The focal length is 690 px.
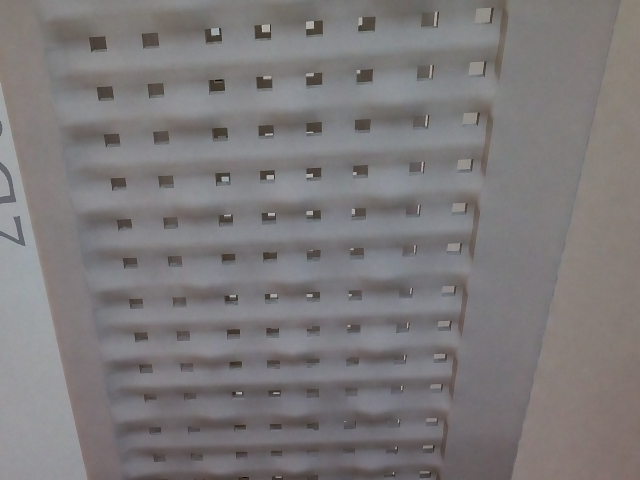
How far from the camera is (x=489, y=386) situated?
0.088 m

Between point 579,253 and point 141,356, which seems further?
point 579,253

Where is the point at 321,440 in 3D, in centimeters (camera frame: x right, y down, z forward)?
(0.0, 2.7, 9.3)

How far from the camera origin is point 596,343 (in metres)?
0.191

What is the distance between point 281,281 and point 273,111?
2.0cm

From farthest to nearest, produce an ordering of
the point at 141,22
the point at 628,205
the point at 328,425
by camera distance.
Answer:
1. the point at 628,205
2. the point at 328,425
3. the point at 141,22

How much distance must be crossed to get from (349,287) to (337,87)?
0.024 m

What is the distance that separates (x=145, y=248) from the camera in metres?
0.078

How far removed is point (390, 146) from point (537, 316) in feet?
0.093

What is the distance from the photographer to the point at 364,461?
9.5 centimetres

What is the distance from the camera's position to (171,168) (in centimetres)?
7.3

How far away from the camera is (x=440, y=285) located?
0.081 metres

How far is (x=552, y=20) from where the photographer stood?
64mm

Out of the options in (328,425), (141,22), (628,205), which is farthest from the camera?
(628,205)

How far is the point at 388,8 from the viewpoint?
2.54 inches

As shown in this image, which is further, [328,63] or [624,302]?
[624,302]

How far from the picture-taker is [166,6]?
6.5 centimetres

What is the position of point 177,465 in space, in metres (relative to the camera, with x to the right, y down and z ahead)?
(-0.020, 0.031, 0.095)

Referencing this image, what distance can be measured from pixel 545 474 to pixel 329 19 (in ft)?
0.648

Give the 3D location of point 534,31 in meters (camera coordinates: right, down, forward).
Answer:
(0.020, -0.020, 0.065)

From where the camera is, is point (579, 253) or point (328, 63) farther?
point (579, 253)

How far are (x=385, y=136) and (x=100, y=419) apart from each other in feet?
0.173
